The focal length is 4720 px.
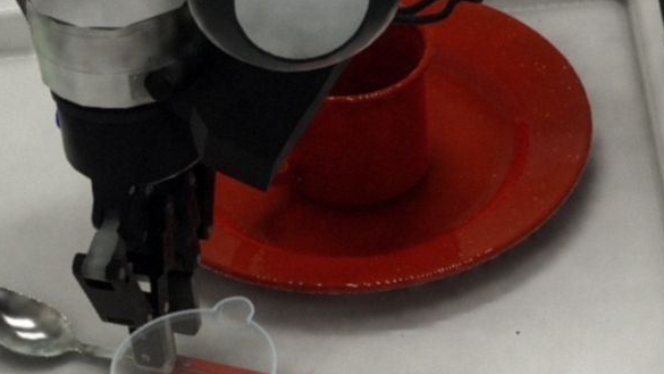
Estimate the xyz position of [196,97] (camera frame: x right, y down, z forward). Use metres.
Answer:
(-0.066, -0.044, 2.294)

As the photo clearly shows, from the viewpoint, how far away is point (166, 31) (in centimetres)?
227.6

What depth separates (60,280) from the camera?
250.5 centimetres

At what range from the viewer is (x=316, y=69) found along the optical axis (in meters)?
2.310

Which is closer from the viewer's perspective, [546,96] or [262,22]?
[262,22]

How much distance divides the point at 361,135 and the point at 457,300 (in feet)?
0.338

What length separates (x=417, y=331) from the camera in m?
2.454

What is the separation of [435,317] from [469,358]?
0.037 metres

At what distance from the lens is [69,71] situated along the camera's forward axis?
7.512 feet

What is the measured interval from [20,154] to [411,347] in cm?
27.5

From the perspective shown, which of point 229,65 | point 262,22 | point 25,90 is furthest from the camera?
point 25,90

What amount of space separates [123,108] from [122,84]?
0.022 meters

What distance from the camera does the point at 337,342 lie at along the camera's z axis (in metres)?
2.452

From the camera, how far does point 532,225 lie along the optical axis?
2.477m

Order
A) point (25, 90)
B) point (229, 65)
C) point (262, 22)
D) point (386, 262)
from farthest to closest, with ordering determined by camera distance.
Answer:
point (25, 90) → point (386, 262) → point (229, 65) → point (262, 22)

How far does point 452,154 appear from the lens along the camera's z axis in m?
2.560

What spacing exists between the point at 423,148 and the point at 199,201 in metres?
0.165

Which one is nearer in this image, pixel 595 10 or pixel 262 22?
pixel 262 22

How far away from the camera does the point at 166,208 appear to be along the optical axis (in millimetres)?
2355

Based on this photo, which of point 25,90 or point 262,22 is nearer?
point 262,22

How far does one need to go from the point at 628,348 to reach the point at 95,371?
0.905 feet

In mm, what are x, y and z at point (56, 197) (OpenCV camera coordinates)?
(-149, 6, 2559)

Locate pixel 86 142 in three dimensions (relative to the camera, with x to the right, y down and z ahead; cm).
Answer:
(-12.1, -2.2, 232.2)
